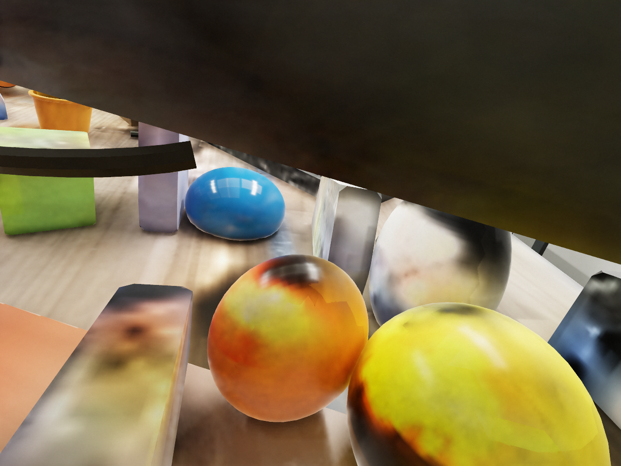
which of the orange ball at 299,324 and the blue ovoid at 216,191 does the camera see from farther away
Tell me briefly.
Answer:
The blue ovoid is more distant.
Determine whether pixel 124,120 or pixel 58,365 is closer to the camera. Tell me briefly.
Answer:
It looks like pixel 58,365 is nearer.
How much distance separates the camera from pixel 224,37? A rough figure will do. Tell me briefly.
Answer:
7 cm from the camera.
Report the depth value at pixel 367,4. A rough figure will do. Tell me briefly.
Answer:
Looks like 5 cm.
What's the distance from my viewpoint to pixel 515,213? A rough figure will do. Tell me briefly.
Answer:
That's 8 cm.
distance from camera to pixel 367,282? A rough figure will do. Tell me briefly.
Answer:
26 cm from the camera.
